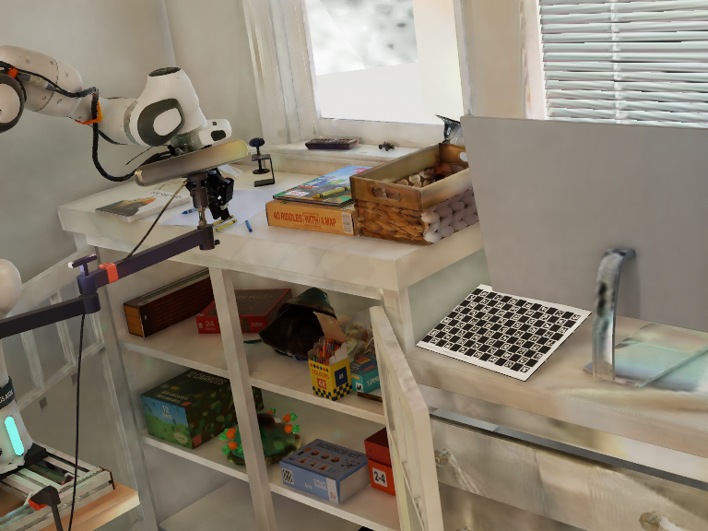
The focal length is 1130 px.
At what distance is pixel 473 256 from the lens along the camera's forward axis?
2.371 meters

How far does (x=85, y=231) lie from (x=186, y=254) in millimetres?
369

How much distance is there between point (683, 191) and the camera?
1878 mm

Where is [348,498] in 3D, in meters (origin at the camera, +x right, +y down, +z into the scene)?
(-0.014, 0.549, 2.663)

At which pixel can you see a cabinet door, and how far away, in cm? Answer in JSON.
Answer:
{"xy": [407, 440], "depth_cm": 197.4}

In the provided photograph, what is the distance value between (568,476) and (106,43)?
171.0 centimetres

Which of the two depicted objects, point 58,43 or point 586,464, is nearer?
point 586,464

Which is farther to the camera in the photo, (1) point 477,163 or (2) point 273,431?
(2) point 273,431

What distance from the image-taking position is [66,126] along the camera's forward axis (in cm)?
292.3

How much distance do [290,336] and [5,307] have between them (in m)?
0.896

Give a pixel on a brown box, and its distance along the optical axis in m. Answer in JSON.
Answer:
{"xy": [152, 312], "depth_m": 3.042}

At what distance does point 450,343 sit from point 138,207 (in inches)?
36.54

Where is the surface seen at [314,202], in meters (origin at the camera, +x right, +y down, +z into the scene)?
(-0.084, -0.135, 2.406)

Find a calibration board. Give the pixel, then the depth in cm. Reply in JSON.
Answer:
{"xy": [497, 345], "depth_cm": 216.1}

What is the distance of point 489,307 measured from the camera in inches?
89.47

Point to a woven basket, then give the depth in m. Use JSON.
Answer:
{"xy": [434, 206], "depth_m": 2.187}

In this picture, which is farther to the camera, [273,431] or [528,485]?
[273,431]

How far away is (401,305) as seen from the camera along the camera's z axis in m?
2.216

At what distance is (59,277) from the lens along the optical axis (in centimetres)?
279.4

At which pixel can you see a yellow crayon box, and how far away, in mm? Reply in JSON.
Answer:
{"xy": [335, 361], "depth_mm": 2483}

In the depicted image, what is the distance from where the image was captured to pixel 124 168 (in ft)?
10.074

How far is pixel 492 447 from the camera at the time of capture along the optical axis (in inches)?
83.61

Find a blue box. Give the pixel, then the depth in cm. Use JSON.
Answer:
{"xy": [349, 489], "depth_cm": 265.3}
